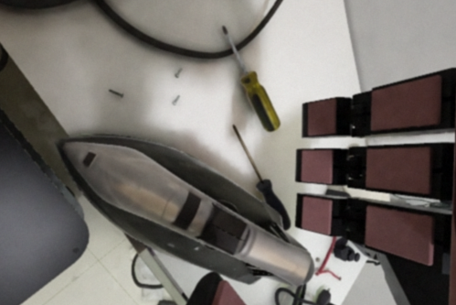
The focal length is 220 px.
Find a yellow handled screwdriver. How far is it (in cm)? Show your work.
Position in the image: (252, 82)
Edges: (222, 25), (275, 130)
Apparent size = √((275 - 222)² + (130 - 25)²) = 118 px
True size ≈ 15.0 cm
Distance = focal length × true size / apparent size = 220 × 15.0 / 118 = 28.0 cm
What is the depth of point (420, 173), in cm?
11.3
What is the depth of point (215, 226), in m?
0.148
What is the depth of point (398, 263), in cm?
15.4
